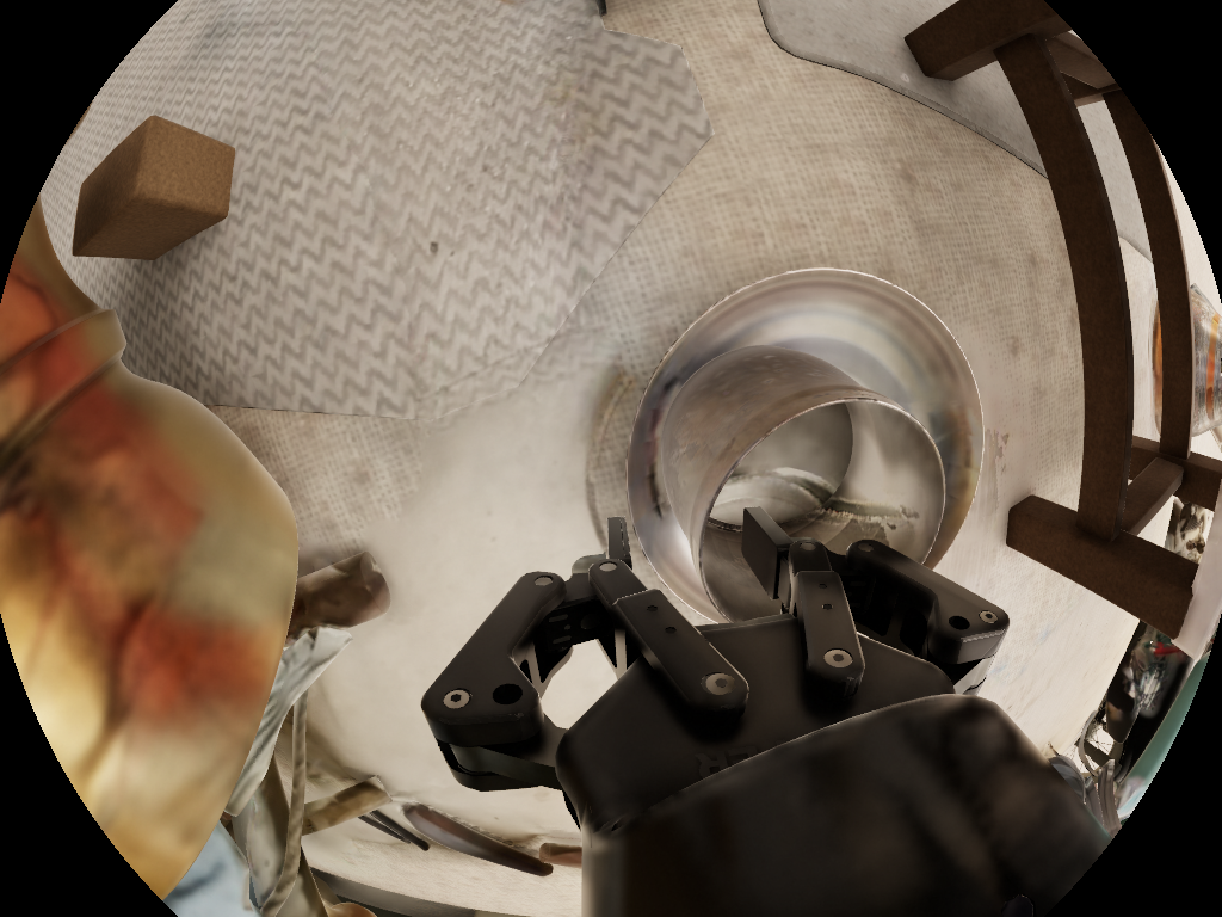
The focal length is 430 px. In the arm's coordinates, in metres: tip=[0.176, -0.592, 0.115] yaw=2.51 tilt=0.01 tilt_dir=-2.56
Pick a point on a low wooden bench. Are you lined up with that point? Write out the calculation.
Low wooden bench: at (1081, 542)
Spot straight below the gripper: (653, 462)
Gap right in the image ~ 0.357 m
Gap up in the image ~ -0.067 m
Image right, in the arm's axes = (cos(yaw), sin(yaw)) = (cos(2.51), sin(2.51)) = (-0.807, 0.590)
Image up, in the arm's axes = (-sin(yaw), cos(yaw)) = (-0.590, -0.807)
Move = gap right * image right + gap up * image up = 0.357 * (-0.807, 0.590) + (-0.067) * (-0.590, -0.807) = (-0.249, 0.265) m
New position = tip + move = (0.176, -0.592) + (-0.249, 0.265) = (-0.073, -0.327) m
Distance to move = sqrt((-0.249)**2 + 0.265**2) = 0.364 m
Lined up (within 0.02 m)? 0.364 >= 0.02, so no
